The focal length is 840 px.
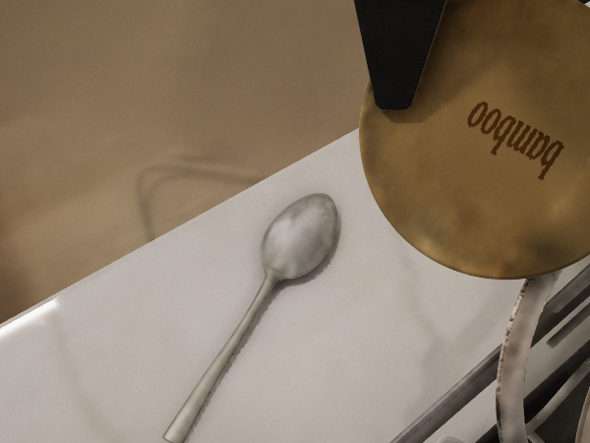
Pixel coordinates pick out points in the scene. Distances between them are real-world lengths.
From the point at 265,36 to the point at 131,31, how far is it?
287 mm

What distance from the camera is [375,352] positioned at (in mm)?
439

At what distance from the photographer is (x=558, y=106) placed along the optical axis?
259 millimetres

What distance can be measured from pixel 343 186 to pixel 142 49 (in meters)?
1.381

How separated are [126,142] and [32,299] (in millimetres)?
349

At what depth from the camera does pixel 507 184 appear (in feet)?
0.860

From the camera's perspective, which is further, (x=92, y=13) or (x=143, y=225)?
(x=92, y=13)

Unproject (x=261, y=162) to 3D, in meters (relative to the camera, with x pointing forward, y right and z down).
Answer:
(1.618, -0.063, -0.111)

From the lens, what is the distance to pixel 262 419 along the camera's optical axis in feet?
1.413

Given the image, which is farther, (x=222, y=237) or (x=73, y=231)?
(x=73, y=231)

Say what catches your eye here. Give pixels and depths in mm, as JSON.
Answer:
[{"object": "bamboo coaster", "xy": [552, 111], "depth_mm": 259}, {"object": "spoon", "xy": [289, 229], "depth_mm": 467}]

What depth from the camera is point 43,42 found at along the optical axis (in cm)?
182.3

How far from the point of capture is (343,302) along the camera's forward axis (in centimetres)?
45.4

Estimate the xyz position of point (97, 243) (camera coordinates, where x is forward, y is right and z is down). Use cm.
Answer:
(158.1, -35.8, 4.1)

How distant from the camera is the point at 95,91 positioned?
1747 mm

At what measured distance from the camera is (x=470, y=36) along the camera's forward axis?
0.862ft

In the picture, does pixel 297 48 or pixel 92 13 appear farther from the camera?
pixel 92 13

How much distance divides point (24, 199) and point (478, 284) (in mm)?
1345
